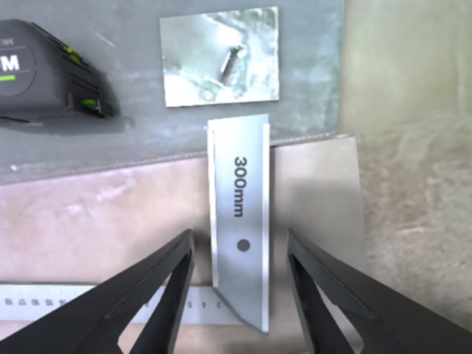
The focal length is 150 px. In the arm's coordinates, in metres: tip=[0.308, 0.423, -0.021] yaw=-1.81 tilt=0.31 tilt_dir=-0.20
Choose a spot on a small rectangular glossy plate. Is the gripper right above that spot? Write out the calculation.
Small rectangular glossy plate: at (225, 73)
Where the gripper would land: (238, 233)
Offset right in the picture ≈ -0.009 m
Offset up in the picture ≈ 0.127 m
Picture right, in the arm's axes = (cos(yaw), sin(yaw)) = (cos(-1.81), sin(-1.81)) = (-0.237, -0.972)
Picture up, in the arm's axes = (-sin(yaw), cos(yaw)) = (0.972, -0.237)
Move = offset right * picture right + offset up * picture up = -0.009 * (-0.237, -0.972) + 0.127 * (0.972, -0.237) = (0.126, -0.021) m
Target = tip + move = (0.308, 0.423) + (0.126, -0.021) = (0.434, 0.402) m
Distance to move = sqrt(0.126^2 + (-0.021)^2) = 0.128 m
Lined up (within 0.02 m)? 0.128 >= 0.02, so no
